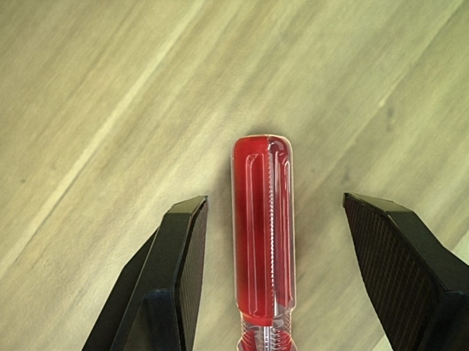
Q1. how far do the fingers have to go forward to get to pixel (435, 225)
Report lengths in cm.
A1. Pixel (435, 225): 0.7 cm.

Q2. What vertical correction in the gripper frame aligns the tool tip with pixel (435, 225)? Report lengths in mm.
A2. It's 16 mm down in the gripper's frame.

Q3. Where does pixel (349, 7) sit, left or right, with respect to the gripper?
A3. For pixel (349, 7), it's right.

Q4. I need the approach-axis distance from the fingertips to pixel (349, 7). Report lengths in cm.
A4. 4.6 cm.

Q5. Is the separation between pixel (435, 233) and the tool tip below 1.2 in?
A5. No

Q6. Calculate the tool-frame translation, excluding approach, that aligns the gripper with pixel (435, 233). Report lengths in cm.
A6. It's 6.8 cm to the right and 1.9 cm down in the gripper's frame.

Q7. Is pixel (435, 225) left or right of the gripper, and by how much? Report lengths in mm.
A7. From here, 68 mm to the right.

